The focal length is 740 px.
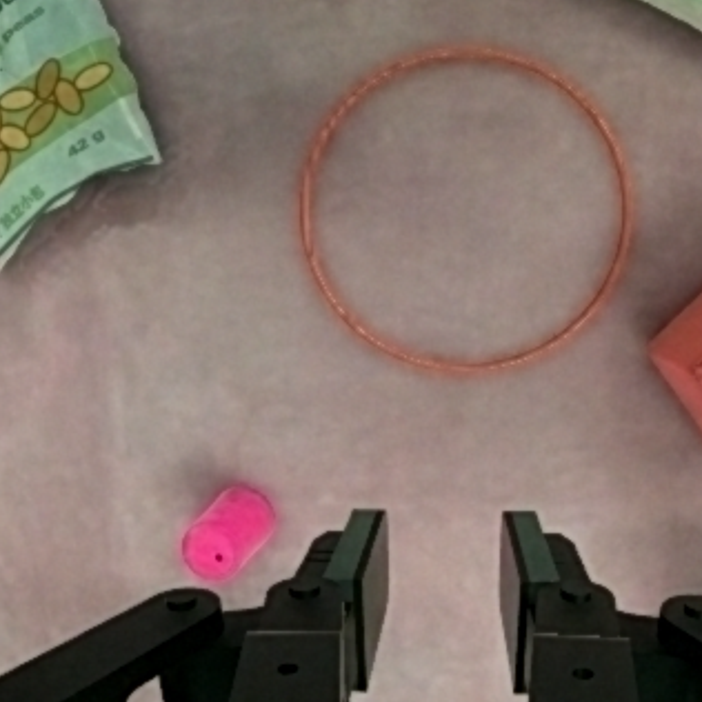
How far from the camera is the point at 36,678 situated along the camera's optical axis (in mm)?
84

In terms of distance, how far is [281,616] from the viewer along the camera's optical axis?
0.332 feet

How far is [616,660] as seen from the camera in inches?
2.98

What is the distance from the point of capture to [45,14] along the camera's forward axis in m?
0.305

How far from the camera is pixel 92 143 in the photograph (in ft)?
1.034

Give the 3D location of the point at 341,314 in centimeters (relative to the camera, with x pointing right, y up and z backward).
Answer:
(-0.4, 1.6, -32.6)

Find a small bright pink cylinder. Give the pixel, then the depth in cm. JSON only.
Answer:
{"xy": [229, 529], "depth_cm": 30.4}

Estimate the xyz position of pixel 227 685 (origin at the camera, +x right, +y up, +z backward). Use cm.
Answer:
(-2.0, -4.9, -10.2)

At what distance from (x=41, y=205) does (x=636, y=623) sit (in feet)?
1.002

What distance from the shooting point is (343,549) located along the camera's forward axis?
128 millimetres

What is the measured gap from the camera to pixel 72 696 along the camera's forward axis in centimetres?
8.0

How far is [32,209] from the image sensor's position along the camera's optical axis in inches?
12.53
